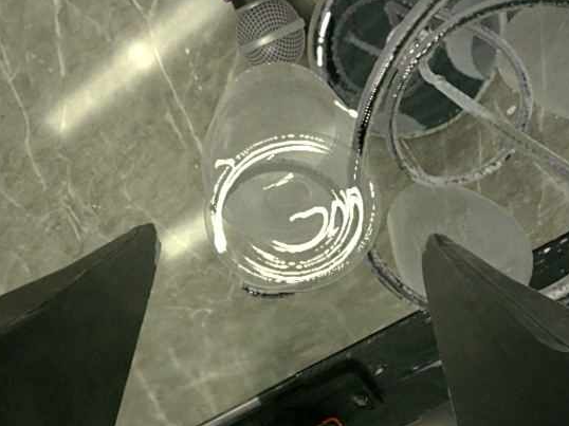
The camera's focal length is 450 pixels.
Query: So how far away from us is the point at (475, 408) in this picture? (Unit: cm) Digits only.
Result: 10.7
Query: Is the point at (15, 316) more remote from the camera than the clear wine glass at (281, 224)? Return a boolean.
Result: False
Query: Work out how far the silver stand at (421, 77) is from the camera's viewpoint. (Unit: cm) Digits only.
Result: 33.5
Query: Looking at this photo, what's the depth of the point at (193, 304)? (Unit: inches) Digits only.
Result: 17.9
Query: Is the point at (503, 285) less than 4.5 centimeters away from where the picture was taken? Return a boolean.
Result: False
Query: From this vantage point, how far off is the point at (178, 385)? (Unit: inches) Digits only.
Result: 19.8
